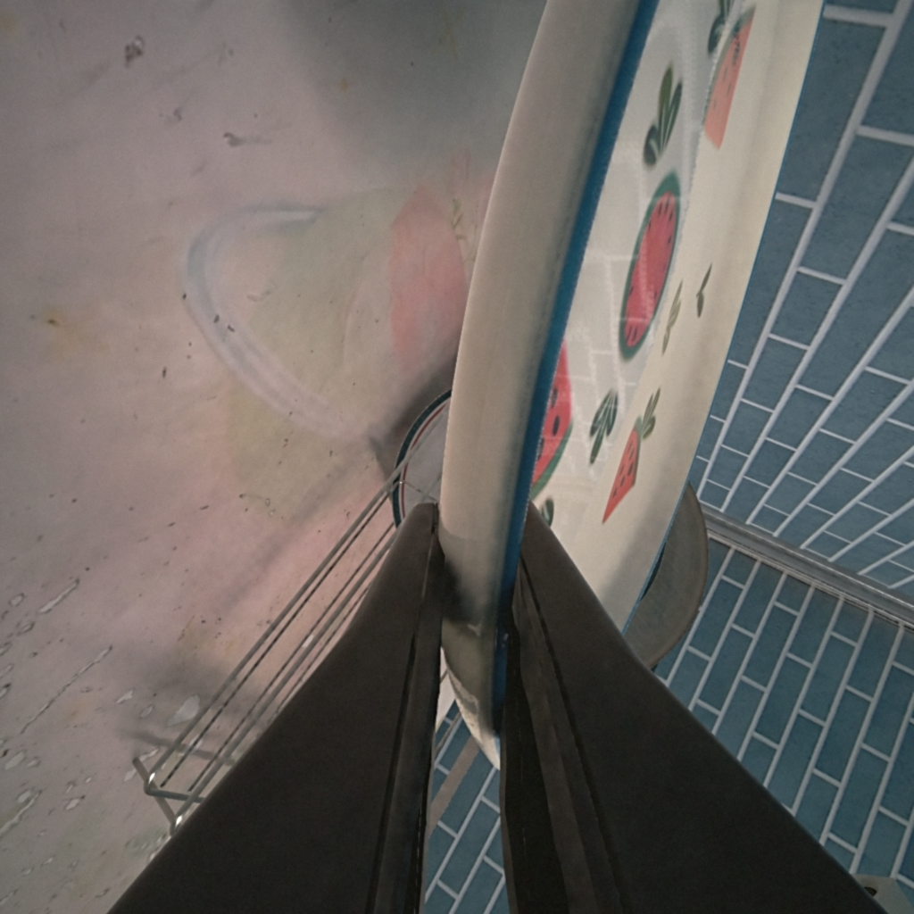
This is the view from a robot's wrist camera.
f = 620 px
need to line the fingers up with the metal wire dish rack at (147, 789), which way, left or right? Return JSON.

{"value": "left"}

How far ahead along the tool axis is the metal wire dish rack at (147, 789) from the TCP in metres? Return JSON.

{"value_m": 0.056}

